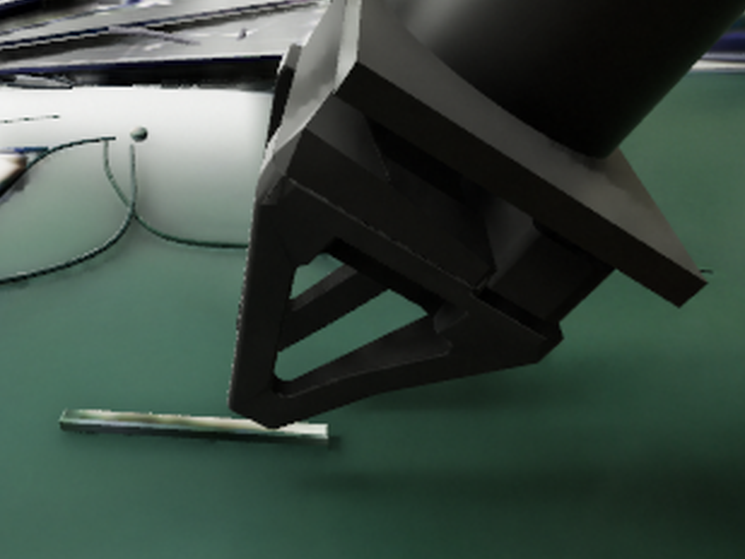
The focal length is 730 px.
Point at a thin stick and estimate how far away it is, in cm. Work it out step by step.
Location: (174, 425)
Endpoints: (60, 419), (327, 435)
Span in the image = √((327 − 60)² + (435 − 419)²) = 267 px
Actual span ≈ 7.7 cm
Depth = focal length × actual span ÷ span in the image = 730 × 7.7 ÷ 267 = 21.1 cm
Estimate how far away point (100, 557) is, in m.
0.180
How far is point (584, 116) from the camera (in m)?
0.125
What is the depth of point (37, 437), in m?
0.212
